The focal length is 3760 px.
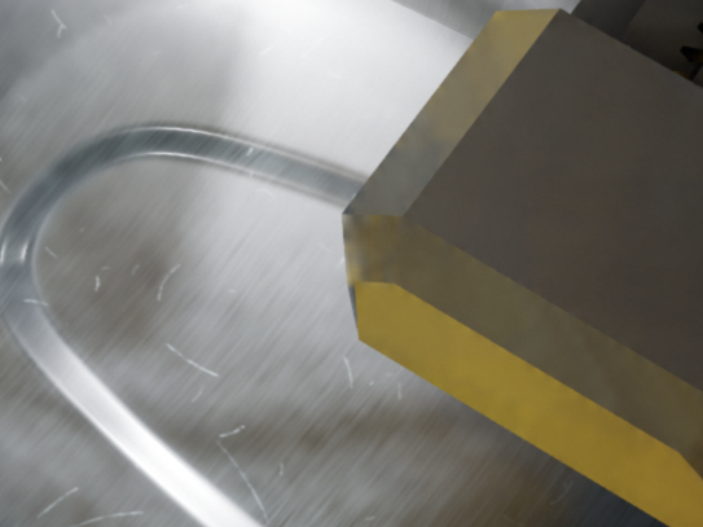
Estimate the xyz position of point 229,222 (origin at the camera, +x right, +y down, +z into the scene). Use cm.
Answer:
(-1.8, -0.6, 56.6)

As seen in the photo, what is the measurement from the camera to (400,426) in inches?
21.69

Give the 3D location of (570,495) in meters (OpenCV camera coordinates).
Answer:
(0.032, 0.034, 0.545)

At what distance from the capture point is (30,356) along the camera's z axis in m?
0.558

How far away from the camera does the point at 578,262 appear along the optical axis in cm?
43.0

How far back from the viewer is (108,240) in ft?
1.859

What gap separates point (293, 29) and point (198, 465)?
7.4 cm

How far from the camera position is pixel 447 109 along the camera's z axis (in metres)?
0.446

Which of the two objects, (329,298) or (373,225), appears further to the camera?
(329,298)

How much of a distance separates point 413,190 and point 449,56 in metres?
0.139

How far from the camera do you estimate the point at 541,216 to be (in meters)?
0.433

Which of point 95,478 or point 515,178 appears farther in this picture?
point 95,478

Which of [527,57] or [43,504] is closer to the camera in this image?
[527,57]

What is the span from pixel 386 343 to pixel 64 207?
0.420 ft

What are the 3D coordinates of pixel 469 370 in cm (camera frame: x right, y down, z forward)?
(1.4, 1.3, 44.3)

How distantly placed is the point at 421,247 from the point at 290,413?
0.122 m

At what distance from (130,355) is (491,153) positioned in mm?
132

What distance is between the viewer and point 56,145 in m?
0.577

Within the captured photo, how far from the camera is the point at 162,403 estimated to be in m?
0.552

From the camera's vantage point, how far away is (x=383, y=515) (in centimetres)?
54.3

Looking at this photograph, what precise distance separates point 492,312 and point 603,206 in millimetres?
18
